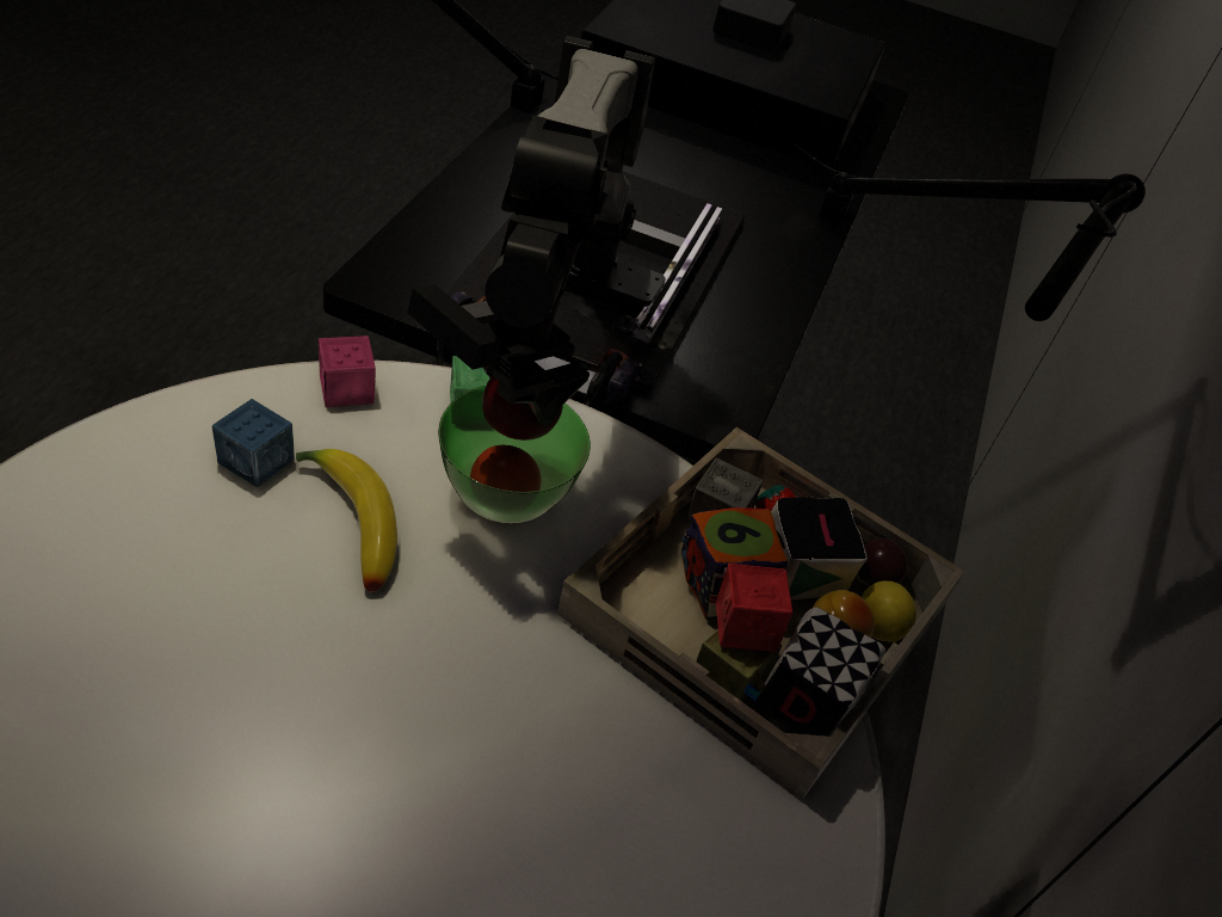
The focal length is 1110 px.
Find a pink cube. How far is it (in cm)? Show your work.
Position in the image: (352, 376)
Edge pixels: (345, 336), (349, 405)
Span in pixels = √((349 − 345)² + (405 − 336)²) = 69 px
True span ≈ 7.6 cm
Depth = focal length × true span ÷ span in pixels = 1110 × 7.6 ÷ 69 = 122.3 cm
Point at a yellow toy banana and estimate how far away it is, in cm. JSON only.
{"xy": [381, 531], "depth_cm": 106.1}
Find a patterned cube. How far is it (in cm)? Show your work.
Position in the image: (804, 695)
Edge pixels: (781, 723), (849, 627)
Span in pixels = √((849 − 781)² + (723 − 627)²) = 118 px
True span ≈ 10.8 cm
Depth = focal length × true span ÷ span in pixels = 1110 × 10.8 ÷ 118 = 101.6 cm
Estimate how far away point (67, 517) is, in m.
1.056
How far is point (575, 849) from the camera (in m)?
0.909
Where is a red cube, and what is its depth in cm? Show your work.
Position in the image: (753, 604)
Edge pixels: (750, 649), (758, 566)
Span in pixels = √((758 − 750)² + (649 − 566)²) = 83 px
True span ≈ 7.5 cm
Depth = focal length × true span ÷ span in pixels = 1110 × 7.5 ÷ 83 = 100.3 cm
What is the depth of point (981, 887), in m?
1.562
